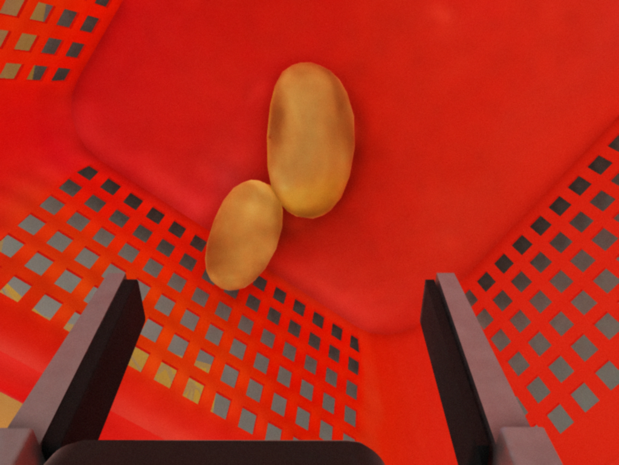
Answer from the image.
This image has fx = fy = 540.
**Is it more than 0.35 meters from the camera to the point at [212, 295]?**
No

**Where along the depth axis is the point at [371, 155], counting from the camera?**
I'd estimate 0.215 meters.

**the depth at the point at [564, 386]?**
Close to 0.178 meters.

**So is the point at [73, 139] further from the camera than 0.1 meters, would you say?**
Yes

**distance camera the point at [489, 237]**
Estimated at 0.230 meters.

**If I drew a straight line from the point at [371, 155] to the point at [73, 139], how long would it be?**
They're about 0.115 meters apart.

**How far does the point at [436, 415] lie from the point of view of this shot?**
It's roughly 0.213 meters from the lens.

**What's the depth to the point at [186, 199]?**
Somewhere near 0.221 meters.

